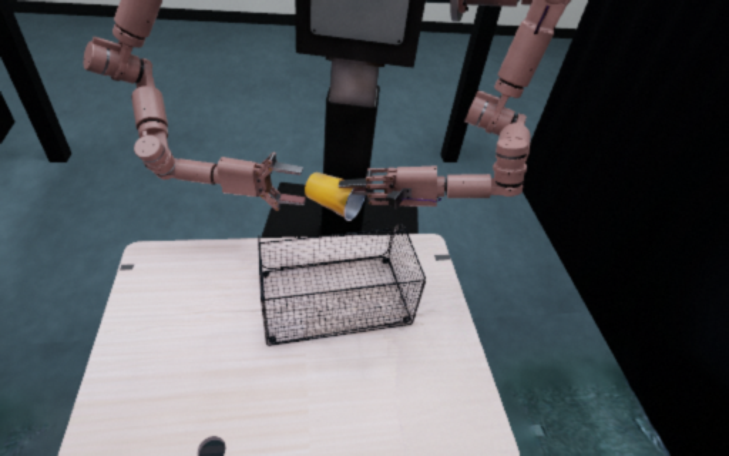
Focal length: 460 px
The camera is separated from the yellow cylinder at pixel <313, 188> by 3.2 ft.
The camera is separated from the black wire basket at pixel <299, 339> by 3.2 ft.
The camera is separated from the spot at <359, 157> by 4.4 ft.
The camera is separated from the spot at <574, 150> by 6.7 ft.
